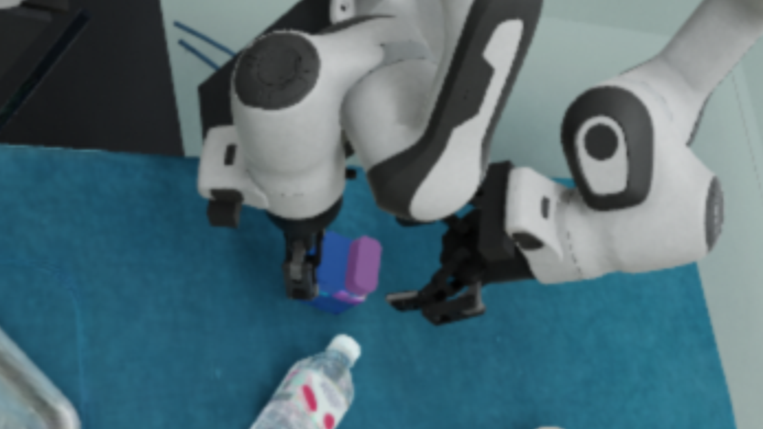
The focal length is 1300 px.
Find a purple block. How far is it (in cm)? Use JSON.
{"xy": [361, 269], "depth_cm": 133.5}
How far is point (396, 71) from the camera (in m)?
1.054
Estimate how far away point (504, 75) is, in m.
0.977
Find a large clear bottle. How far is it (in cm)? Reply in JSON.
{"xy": [328, 386], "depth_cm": 128.7}
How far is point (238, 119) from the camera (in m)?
1.046
